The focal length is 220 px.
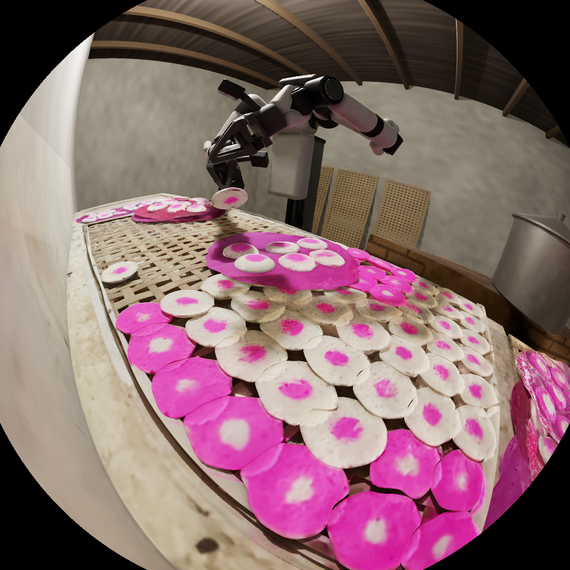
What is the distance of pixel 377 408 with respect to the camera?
7.24 inches

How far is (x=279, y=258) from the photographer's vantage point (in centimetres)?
47.1

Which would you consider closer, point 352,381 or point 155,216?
point 352,381

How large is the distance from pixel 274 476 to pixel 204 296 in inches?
10.51

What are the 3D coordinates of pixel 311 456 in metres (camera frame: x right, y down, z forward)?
(0.022, 0.141, 0.140)

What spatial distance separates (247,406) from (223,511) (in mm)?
104

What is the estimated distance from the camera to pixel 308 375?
0.722 ft

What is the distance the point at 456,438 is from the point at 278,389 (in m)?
0.21

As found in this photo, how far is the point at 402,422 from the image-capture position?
0.18 meters

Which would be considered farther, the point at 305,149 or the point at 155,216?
the point at 305,149

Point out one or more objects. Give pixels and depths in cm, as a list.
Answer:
- tan woven tray (216,477): 11.4 cm
- cracker (409,465): 12.7 cm

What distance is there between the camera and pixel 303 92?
28.6 centimetres

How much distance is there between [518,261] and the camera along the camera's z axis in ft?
1.76

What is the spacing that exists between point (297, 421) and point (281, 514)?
8.6 cm

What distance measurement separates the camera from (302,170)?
0.77m

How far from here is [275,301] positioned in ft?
1.08

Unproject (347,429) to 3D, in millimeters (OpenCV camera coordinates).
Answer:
(57, 133, 165)

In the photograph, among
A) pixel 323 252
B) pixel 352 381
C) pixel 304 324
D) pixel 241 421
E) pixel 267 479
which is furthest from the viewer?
pixel 323 252
